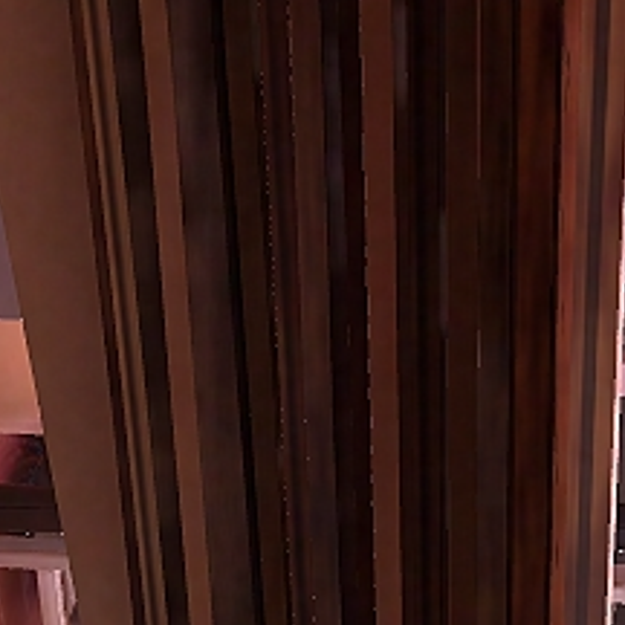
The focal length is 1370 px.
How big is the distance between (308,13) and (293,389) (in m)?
0.040

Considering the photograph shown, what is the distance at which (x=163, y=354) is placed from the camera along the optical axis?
16.6 cm

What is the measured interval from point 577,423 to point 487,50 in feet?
0.139

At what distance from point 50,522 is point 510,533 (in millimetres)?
1826

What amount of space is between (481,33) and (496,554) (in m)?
0.051

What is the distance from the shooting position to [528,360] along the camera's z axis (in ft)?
0.378

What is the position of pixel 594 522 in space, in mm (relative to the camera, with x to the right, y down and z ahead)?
(17, 13, 85)

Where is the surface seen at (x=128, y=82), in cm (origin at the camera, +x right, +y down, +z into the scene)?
(-2.0, -2.5, 14.8)

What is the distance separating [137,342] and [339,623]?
3.8 cm

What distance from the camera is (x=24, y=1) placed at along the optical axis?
0.592 ft

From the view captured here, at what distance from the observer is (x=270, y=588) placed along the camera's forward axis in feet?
0.569

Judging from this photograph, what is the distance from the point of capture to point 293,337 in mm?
140

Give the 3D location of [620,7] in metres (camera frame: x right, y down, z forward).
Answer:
(0.016, -0.016, 0.071)

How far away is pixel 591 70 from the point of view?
0.240ft

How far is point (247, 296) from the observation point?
0.157 m

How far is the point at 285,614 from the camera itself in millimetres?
175

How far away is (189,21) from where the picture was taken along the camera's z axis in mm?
144
